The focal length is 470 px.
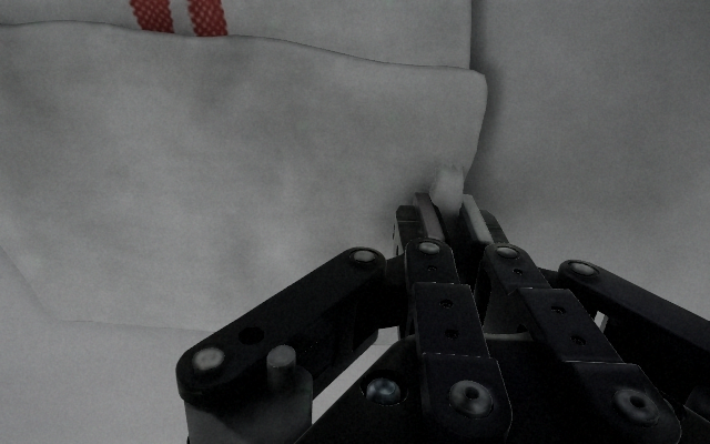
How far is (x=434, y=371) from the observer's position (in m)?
0.076

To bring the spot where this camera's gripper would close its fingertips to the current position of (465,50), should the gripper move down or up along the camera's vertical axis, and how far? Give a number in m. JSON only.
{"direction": "up", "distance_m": 0.047}

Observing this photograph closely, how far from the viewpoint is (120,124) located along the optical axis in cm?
14.7

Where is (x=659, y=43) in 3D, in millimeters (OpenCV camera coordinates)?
(89, -52, 138)

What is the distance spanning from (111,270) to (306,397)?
13.7cm

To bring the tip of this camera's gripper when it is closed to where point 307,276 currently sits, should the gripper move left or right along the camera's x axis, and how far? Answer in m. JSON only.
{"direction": "left", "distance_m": 0.040}

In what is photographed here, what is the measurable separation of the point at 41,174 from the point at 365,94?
11.3 centimetres

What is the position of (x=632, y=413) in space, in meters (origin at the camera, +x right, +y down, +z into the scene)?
(0.042, 0.029, 0.071)

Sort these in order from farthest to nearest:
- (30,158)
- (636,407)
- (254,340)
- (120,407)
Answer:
(120,407) → (30,158) → (254,340) → (636,407)

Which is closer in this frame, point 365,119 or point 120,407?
point 365,119

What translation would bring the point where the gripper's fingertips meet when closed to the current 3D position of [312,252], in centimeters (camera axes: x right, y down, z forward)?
(-4.6, 1.3, 1.3)

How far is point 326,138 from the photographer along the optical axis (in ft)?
0.492

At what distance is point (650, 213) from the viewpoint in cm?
18.3

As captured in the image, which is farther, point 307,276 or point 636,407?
point 307,276

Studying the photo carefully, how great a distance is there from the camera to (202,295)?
0.661 ft

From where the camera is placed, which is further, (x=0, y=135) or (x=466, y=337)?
(x=0, y=135)

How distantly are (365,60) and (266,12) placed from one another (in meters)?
0.029

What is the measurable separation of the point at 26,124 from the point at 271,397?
0.401 ft

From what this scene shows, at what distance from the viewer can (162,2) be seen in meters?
0.124

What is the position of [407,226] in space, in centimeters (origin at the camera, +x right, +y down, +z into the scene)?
(1.6, 0.2, 14.6)

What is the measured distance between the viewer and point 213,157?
15.4 centimetres

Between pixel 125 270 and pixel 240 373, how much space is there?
12.9cm

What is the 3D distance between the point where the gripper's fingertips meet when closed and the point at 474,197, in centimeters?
1.9

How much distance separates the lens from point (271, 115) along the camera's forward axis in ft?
0.473

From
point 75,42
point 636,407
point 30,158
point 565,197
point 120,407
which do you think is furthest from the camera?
point 120,407

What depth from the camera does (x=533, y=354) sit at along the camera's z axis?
9.3 centimetres

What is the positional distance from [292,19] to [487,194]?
0.308ft
